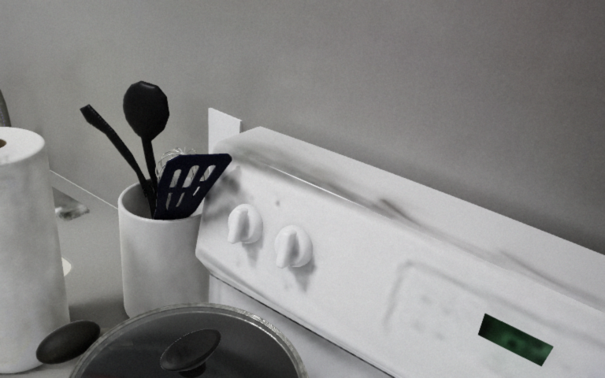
- the black utensil at pixel x=100, y=123 depth (from camera): 26.3 inches
- the spot at pixel x=551, y=327 distance to camera: 15.7 inches
- d(the dark blue slotted spatula at pixel x=166, y=176, the spot at pixel x=551, y=327): 16.0 inches
- the black ladle at pixel x=148, y=101 distance to camera: 24.6 inches
- camera-to-dark blue slotted spatula at pixel x=166, y=176 distance: 21.3 inches
